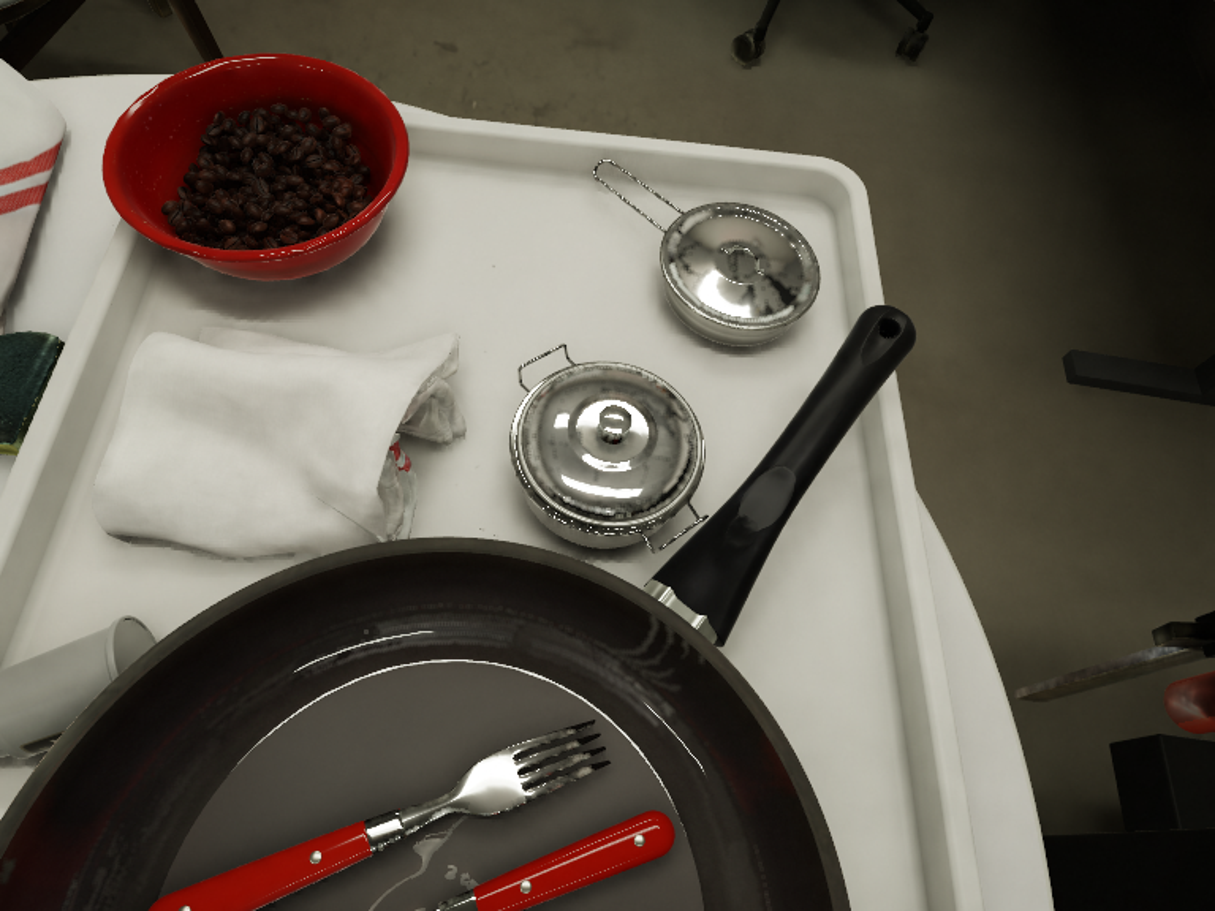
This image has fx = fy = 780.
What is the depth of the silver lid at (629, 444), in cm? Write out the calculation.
Real span: about 9.5 cm
Edges: (515, 444), (702, 444)
Span in the image = 702 - 515 = 187 px
Depth = focal length * real span / span in the image = 780 * 9.5 / 187 = 39.6 cm
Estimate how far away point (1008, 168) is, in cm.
170.6
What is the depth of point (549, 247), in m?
0.496
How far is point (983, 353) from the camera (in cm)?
145.5
